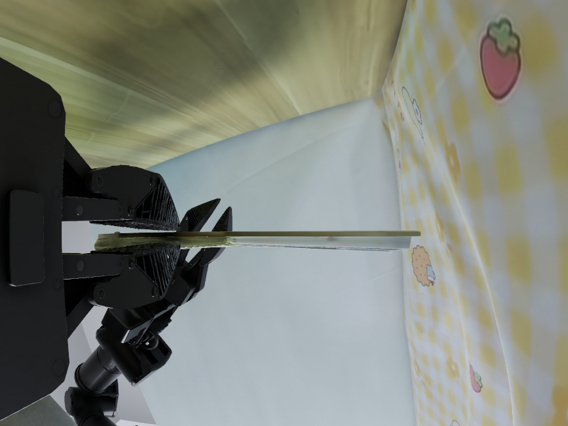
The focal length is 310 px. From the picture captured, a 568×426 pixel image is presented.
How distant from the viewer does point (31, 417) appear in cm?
18.0

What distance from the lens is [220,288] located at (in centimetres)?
63.8

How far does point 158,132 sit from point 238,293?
358 millimetres

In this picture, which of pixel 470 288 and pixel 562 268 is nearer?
pixel 562 268

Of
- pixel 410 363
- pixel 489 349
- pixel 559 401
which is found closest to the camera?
pixel 559 401

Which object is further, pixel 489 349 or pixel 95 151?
pixel 95 151

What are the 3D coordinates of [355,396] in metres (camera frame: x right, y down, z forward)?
(0.153, 0.396, 0.583)

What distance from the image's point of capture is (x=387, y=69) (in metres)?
0.408

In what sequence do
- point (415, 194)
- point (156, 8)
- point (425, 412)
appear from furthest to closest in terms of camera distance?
point (425, 412)
point (415, 194)
point (156, 8)

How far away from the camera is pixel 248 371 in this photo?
0.637 metres

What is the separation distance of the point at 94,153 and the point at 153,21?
1.085ft

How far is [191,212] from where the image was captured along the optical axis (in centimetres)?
45.3

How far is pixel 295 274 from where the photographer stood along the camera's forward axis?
0.602 m

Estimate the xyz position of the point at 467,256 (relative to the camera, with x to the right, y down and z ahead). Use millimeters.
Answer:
(179, 43, 268)

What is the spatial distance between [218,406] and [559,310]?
76.7 cm

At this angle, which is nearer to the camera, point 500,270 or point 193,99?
point 500,270

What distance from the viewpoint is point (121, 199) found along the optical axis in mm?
118

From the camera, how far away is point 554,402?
8.6cm

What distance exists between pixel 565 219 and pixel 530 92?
0.186 feet

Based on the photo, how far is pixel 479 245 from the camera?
0.182 meters

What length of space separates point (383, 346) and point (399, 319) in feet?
0.215

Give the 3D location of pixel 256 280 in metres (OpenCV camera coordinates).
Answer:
(-0.055, 0.136, 0.621)

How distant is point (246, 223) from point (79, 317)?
528 millimetres
